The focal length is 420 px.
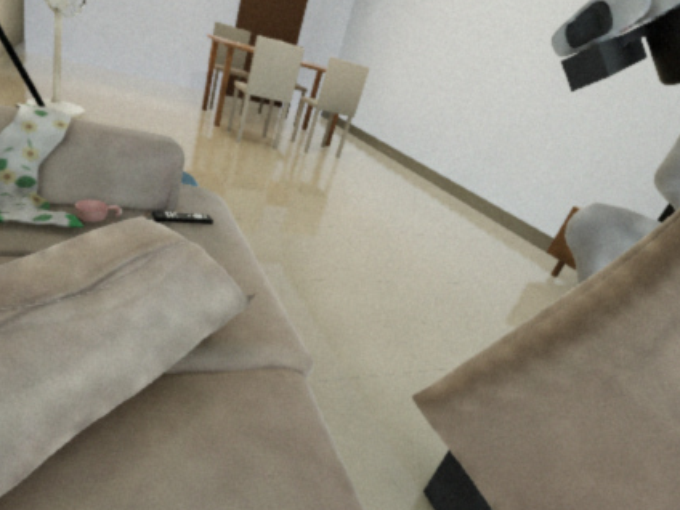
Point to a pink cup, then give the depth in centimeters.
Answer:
[93, 209], 94.4 centimeters

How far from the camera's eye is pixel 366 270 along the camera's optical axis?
2139 mm

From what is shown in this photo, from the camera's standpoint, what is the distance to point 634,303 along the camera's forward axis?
369 millimetres

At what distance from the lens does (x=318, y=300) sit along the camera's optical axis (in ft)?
5.701

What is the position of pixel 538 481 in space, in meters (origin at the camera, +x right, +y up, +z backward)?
(0.223, -0.262, -0.524)

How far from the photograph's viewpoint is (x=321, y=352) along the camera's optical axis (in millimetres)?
1455

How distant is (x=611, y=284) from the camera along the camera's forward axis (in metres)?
0.391

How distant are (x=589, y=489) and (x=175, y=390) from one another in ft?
1.725

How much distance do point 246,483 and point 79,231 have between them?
25.77 inches

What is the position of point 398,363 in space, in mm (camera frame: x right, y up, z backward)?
(196, -386, -1548)

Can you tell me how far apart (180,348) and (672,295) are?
21.34 inches

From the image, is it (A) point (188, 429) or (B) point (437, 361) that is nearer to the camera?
(A) point (188, 429)

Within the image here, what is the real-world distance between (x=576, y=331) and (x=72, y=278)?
1.921 feet

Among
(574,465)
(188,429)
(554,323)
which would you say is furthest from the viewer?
(188,429)

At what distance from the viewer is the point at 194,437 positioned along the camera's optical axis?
563mm

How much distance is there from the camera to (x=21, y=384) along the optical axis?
1.310 ft

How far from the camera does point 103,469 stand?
480mm

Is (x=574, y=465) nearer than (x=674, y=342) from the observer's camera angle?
No

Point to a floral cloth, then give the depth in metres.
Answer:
(10, 201), 0.831 metres
